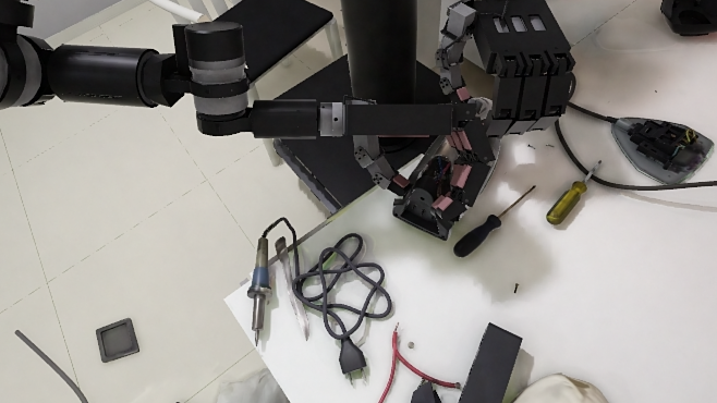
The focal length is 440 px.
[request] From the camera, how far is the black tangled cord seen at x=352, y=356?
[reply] 628 millimeters
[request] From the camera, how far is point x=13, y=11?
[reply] 455 millimeters
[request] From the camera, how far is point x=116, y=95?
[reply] 514 millimeters
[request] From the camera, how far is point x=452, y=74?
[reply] 709 millimeters
